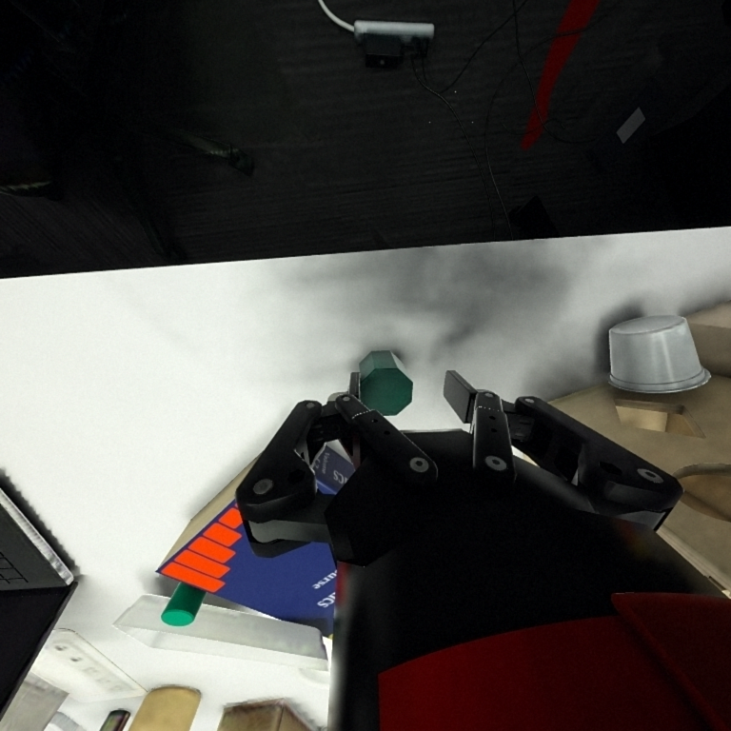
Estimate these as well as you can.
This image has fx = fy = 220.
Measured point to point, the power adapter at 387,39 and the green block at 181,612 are 123 centimeters apart.
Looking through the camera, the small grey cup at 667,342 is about 15 centimeters away.
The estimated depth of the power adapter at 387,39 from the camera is 61 centimeters.
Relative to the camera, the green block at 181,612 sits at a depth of 20 centimeters.
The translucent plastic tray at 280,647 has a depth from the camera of 22 centimeters.
